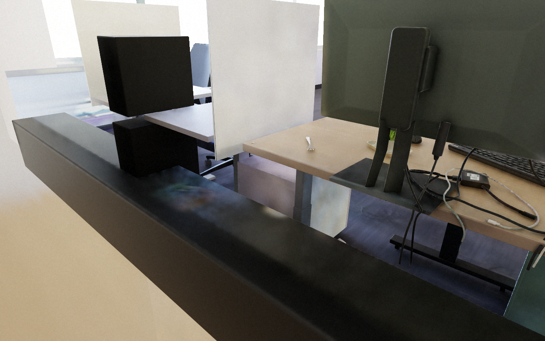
Tell me how far into the scene the spot at (325, 110) sits, measured from the camera. Report lengths in m.
Approx. 1.09 m
Depth to the black cable at (456, 198), please. Report lengths in m.
Approx. 0.79 m
What's the 3D distance the spot at (109, 166) to the black cable at (456, 198), in m?
Approx. 1.78 m
in the picture how much farther away the spot at (109, 166) is than the spot at (479, 321)
Report lengths in m.
Approx. 0.97 m
